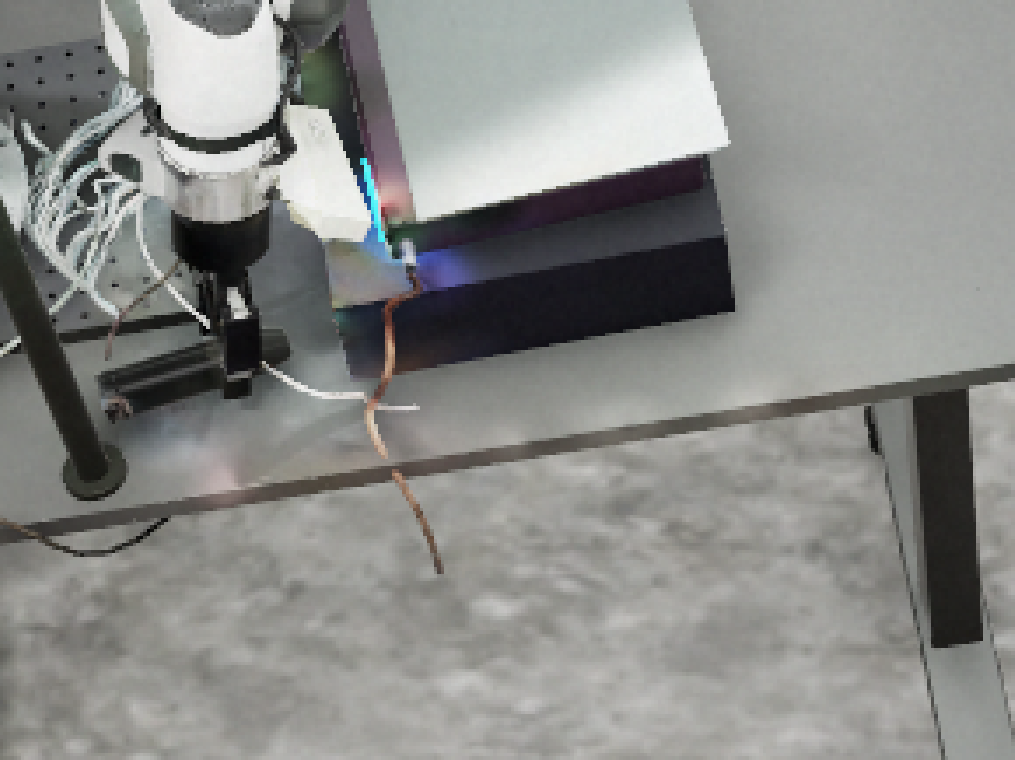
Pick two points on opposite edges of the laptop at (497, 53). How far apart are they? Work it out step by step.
Actual size: about 26.4 cm
Opposite edges: (353, 95), (685, 0)
Apparent size = sqrt((685 - 353)^2 + (95 - 0)^2) = 345 px
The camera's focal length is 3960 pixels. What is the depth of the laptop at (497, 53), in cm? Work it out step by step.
Depth = focal length * actual size / apparent size = 3960 * 26.4 / 345 = 303.0 cm
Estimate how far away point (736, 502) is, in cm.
398.8
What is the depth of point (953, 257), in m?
3.03
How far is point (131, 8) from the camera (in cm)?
286.6
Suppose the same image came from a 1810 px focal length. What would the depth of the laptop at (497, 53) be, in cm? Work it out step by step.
Depth = focal length * actual size / apparent size = 1810 * 26.4 / 345 = 138.5 cm
